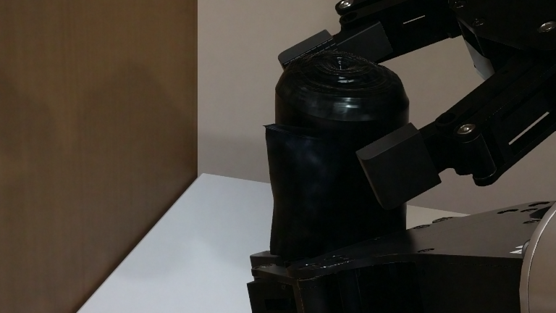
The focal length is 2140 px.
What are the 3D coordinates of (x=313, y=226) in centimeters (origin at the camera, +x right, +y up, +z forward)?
(1.0, -2.1, 63.8)

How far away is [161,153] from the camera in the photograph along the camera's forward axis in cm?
144.1

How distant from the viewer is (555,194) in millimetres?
1435

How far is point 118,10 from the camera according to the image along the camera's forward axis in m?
1.329

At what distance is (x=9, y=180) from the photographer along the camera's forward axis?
3.962 ft

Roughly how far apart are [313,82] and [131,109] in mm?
753

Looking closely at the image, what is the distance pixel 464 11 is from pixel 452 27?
1.36 inches

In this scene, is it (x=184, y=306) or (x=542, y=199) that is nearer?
(x=184, y=306)

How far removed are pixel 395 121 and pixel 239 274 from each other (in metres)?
0.756

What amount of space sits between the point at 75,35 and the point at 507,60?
26.06 inches

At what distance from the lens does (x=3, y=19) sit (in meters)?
1.169

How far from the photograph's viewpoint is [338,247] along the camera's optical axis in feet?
2.093

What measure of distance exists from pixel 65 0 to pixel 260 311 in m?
0.649

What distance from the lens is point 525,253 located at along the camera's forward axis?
1.755 ft

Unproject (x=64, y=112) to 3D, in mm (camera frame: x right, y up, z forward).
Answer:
(-127, 26, 1271)

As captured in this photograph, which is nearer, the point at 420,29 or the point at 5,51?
the point at 420,29

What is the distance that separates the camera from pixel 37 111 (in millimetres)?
1232

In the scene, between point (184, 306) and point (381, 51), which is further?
point (184, 306)

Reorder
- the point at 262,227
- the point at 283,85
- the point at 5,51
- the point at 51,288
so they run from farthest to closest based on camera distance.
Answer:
the point at 262,227, the point at 51,288, the point at 5,51, the point at 283,85

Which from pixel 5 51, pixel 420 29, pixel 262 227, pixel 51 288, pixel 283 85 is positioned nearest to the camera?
pixel 283 85

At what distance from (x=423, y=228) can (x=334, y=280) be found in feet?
0.135

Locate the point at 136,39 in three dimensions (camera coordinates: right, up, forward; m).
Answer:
(-0.090, 0.075, 1.366)

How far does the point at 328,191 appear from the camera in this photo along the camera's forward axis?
630mm
